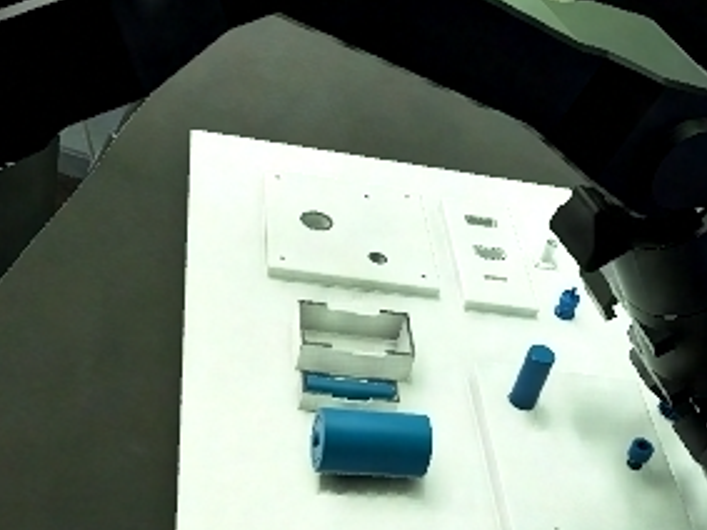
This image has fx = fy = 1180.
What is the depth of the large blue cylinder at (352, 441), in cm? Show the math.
Actual span ≈ 6.2 cm
Opposite edges: (310, 439), (431, 445)
Span in the image = √((431 − 310)² + (445 − 439)²) = 121 px
Distance = focal length × actual span ÷ span in the image = 1180 × 6.2 ÷ 121 = 60.5 cm
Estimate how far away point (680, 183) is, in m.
0.442
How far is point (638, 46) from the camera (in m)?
0.430
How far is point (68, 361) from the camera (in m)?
0.633
